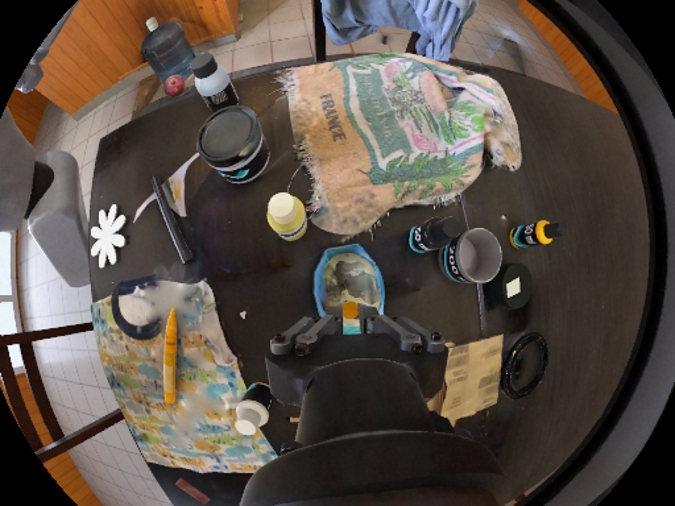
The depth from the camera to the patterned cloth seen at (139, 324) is 26.5 cm.
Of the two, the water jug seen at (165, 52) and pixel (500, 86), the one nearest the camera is pixel (500, 86).
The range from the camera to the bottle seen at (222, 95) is 26.2 cm.
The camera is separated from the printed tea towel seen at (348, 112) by 30.9 cm.
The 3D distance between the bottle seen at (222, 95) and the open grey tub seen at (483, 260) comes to 40.6 cm.
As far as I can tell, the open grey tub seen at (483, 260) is 28.6 cm from the camera.
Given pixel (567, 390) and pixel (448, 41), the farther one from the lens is pixel (448, 41).
